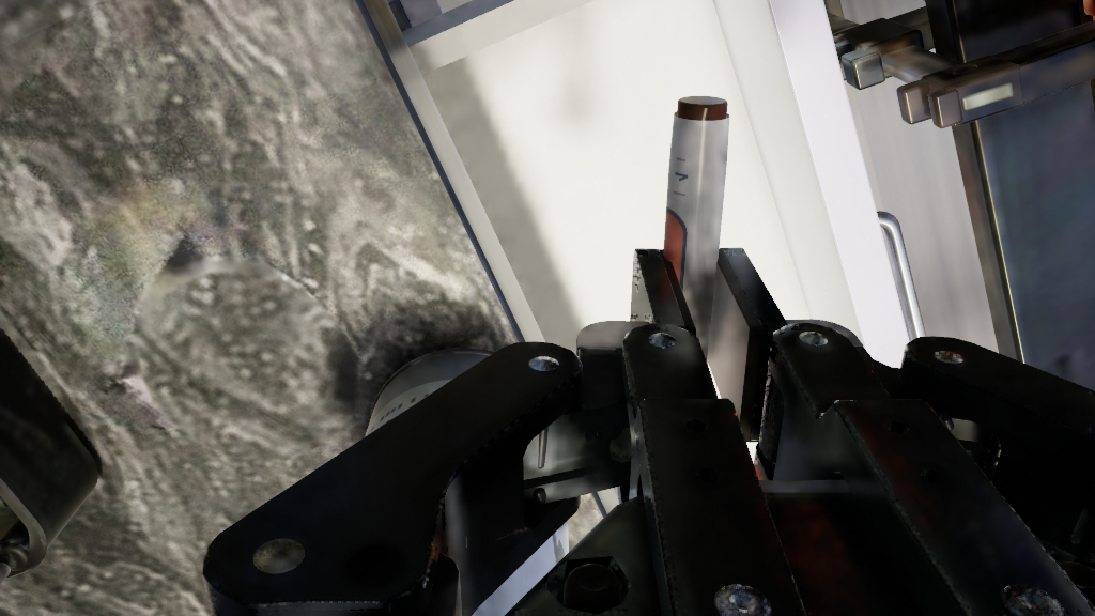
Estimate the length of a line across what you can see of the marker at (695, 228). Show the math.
Physical size ≈ 1.0 cm
Edge pixels: (665, 226), (720, 230)
Size in the image = √((720 - 665)² + (230 - 226)²) = 55 px
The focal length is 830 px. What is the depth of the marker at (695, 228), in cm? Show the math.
Distance = focal length × physical size / size in the image = 830 × 1.0 / 55 = 15.1 cm
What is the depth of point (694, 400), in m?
0.101
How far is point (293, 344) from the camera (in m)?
0.312
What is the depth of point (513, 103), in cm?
45.7
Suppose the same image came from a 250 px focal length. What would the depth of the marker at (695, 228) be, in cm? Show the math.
Distance = focal length × physical size / size in the image = 250 × 1.0 / 55 = 4.5 cm
